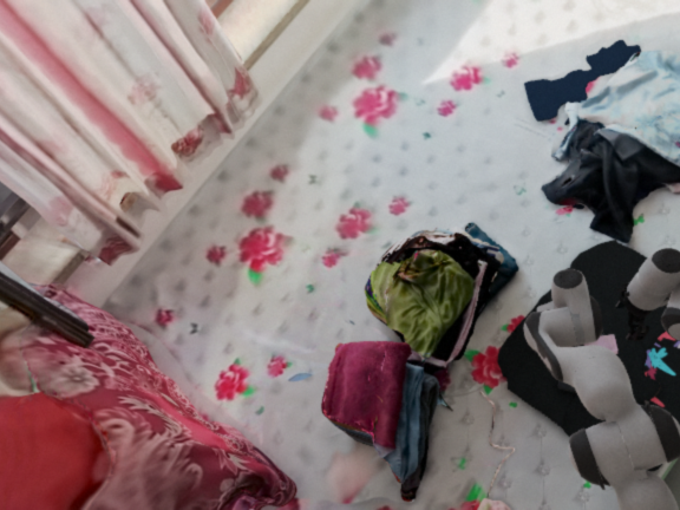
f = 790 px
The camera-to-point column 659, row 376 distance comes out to two hundred twenty centimetres.
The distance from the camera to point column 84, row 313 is two hundred sixty-two centimetres.
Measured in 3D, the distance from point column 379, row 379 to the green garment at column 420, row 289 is twenty-nine centimetres.
